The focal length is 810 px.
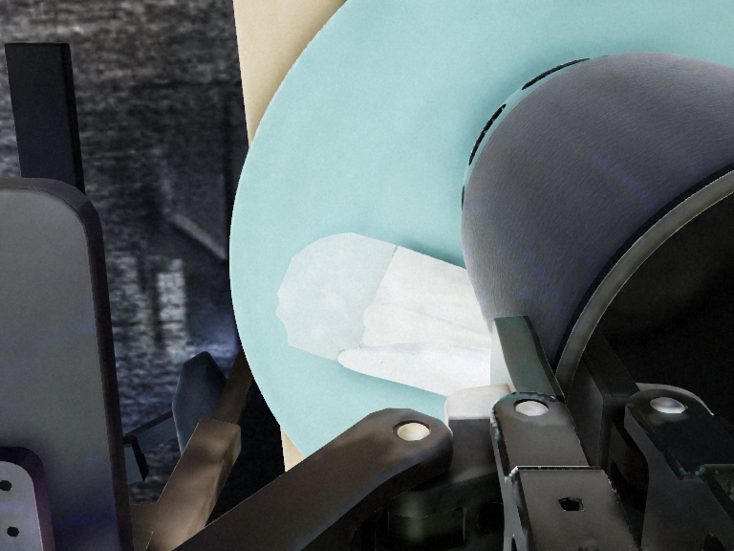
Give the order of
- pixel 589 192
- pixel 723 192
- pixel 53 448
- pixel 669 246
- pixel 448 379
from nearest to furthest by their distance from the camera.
pixel 723 192, pixel 589 192, pixel 669 246, pixel 448 379, pixel 53 448

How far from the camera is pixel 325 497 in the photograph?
100 millimetres

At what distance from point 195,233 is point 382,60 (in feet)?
2.845

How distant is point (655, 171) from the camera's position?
143 mm

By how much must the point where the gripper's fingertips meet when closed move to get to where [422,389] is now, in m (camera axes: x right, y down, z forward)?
(-0.011, 0.030, 0.171)

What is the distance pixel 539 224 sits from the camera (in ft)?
0.564

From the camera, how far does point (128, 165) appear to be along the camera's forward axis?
1.088 metres

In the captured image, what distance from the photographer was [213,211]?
1.108 metres

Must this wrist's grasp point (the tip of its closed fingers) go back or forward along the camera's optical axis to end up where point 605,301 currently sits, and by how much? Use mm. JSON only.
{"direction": "back", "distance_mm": 35}

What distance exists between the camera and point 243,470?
1248 millimetres

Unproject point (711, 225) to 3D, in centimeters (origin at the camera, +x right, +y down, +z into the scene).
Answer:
(11.6, -1.7, 27.3)

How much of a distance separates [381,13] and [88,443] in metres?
0.229

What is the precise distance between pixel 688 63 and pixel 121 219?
1.000 meters

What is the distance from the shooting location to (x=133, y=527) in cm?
40.3

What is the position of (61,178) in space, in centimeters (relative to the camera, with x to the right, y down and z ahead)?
(-37.3, -11.8, 99.2)

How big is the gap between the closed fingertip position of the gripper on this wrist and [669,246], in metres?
0.132

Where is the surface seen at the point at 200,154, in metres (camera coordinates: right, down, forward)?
(-0.222, -0.161, 1.082)

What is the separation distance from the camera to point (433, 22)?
0.282 m

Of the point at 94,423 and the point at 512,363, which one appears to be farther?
the point at 94,423

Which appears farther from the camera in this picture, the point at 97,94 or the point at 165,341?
the point at 165,341

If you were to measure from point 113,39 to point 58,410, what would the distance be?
0.784 metres

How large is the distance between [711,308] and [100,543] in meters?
0.291

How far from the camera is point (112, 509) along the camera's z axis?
0.379 m

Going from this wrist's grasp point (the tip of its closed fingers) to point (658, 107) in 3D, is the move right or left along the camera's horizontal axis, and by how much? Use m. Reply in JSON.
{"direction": "right", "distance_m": 0.027}

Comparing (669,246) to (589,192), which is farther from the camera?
(669,246)

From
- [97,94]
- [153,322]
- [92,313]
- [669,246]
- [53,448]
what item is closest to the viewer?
[669,246]

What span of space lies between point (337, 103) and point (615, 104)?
5.00 inches
